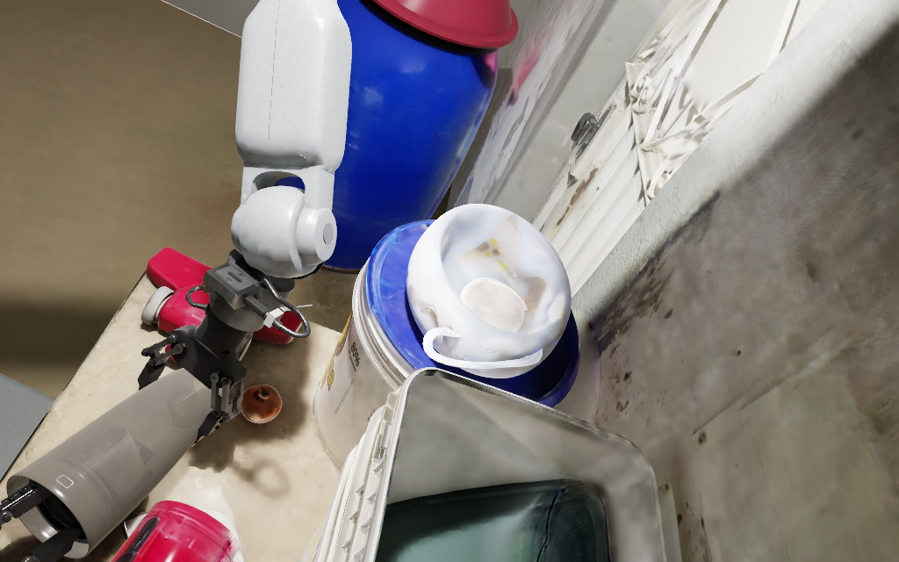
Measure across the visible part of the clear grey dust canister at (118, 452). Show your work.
Actual size ≈ 9.5 cm
Edge pixels: (90, 422), (152, 488)
Apparent size = sqrt((152 - 90)^2 + (488 - 422)^2) = 91 px
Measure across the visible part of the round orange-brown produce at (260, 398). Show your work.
Actual size ≈ 4.9 cm
Edge pixels: (260, 384), (260, 423)
Apparent size = 423 - 384 = 39 px
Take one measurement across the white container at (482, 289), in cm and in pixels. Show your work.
Actual size ≈ 18.1 cm
Edge pixels: (408, 264), (568, 318)
Apparent size = sqrt((568 - 408)^2 + (318 - 264)^2) = 169 px
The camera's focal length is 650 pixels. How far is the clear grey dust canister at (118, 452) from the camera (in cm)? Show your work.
Distance = focal length * actual size / apparent size = 650 * 9.5 / 91 = 67.9 cm
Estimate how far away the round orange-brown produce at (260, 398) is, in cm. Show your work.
Distance = focal length * actual size / apparent size = 650 * 4.9 / 39 = 81.7 cm
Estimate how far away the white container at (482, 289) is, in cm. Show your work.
Distance = focal length * actual size / apparent size = 650 * 18.1 / 169 = 69.6 cm
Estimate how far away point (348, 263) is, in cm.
226.3
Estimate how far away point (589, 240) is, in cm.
141.5
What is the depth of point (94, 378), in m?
0.798
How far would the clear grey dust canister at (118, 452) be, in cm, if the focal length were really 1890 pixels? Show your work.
Distance = focal length * actual size / apparent size = 1890 * 9.5 / 91 = 197.3 cm
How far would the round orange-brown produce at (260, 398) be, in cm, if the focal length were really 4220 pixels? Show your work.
Distance = focal length * actual size / apparent size = 4220 * 4.9 / 39 = 530.2 cm
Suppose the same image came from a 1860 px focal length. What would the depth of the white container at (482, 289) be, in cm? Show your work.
Distance = focal length * actual size / apparent size = 1860 * 18.1 / 169 = 199.2 cm
